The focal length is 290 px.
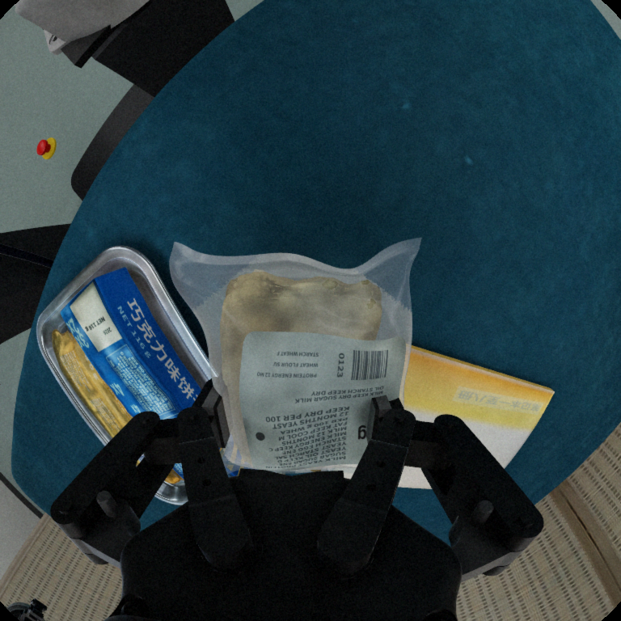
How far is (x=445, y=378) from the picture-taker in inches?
8.58

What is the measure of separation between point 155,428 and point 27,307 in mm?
528

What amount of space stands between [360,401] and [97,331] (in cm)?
18.0

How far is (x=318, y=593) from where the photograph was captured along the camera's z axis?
4.0 cm

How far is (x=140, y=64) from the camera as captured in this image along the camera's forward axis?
19.6 cm

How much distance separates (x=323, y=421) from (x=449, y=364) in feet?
0.48

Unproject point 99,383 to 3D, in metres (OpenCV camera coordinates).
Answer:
(-0.186, 0.064, 0.207)

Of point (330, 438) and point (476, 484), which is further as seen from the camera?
point (330, 438)

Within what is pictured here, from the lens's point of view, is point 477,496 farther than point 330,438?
No

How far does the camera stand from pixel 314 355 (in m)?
0.10

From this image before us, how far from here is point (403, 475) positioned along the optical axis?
249 mm

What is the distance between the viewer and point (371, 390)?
0.369ft

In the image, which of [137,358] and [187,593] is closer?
[187,593]

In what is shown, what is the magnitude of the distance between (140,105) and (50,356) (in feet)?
2.83

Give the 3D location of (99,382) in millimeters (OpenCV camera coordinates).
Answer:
(-186, 63, 206)

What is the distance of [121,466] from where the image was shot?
7.0 centimetres

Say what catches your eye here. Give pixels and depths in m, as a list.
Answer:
- blue biscuit box (125, 358): 0.175 m

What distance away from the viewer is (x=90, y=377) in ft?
0.67
